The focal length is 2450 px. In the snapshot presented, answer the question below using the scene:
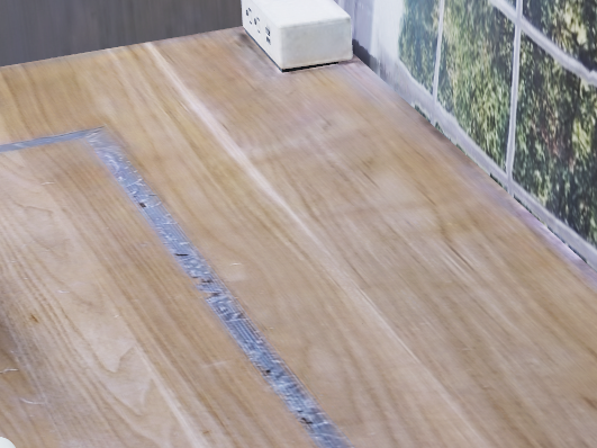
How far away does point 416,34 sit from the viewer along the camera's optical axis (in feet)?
7.21

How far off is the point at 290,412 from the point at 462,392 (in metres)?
0.12

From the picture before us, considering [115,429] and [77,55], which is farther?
[77,55]

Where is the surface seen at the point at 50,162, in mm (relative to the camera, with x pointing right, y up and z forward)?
(-214, 53, 2118)

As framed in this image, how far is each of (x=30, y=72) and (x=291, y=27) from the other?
0.26 meters

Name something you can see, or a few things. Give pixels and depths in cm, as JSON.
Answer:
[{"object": "white box", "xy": [310, 21], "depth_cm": 227.2}]

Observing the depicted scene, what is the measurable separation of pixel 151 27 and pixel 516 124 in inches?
70.21

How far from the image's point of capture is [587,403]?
163.5 cm

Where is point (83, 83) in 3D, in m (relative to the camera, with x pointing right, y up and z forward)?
(-0.201, 0.131, 2.298)

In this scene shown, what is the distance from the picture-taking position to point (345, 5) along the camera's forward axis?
2.41 meters

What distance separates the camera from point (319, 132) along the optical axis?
2136 millimetres

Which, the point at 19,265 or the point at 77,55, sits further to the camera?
the point at 77,55

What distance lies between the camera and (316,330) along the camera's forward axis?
5.809ft

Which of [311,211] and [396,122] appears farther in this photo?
[396,122]

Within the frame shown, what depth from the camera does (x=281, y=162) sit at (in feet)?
6.81

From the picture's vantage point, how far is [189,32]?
3700mm

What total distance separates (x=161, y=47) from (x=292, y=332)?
66.9 cm

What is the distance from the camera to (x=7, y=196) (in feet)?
6.74
